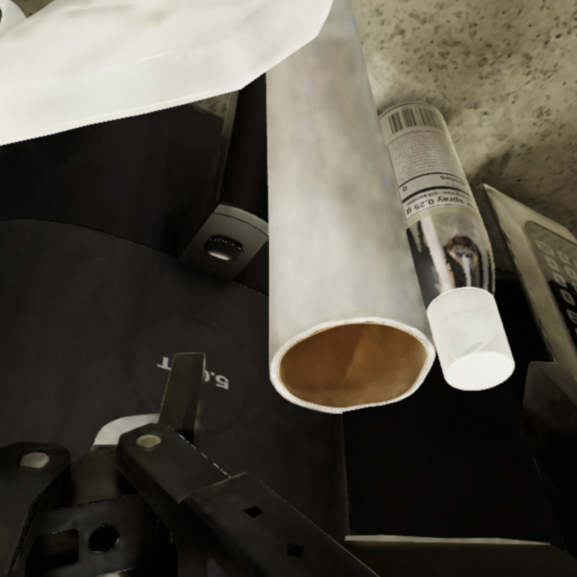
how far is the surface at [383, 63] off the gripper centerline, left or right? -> Seen from the wrist camera, the surface at [383, 63] is offset from the fingertips by 6.2 cm right.
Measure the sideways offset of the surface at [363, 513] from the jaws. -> The horizontal offset in the image from the tool tip to the surface at [363, 513] is 5.1 cm right.
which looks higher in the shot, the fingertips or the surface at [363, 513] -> The fingertips are higher in the shot.
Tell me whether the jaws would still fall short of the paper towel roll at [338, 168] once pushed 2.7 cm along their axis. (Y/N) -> Y.
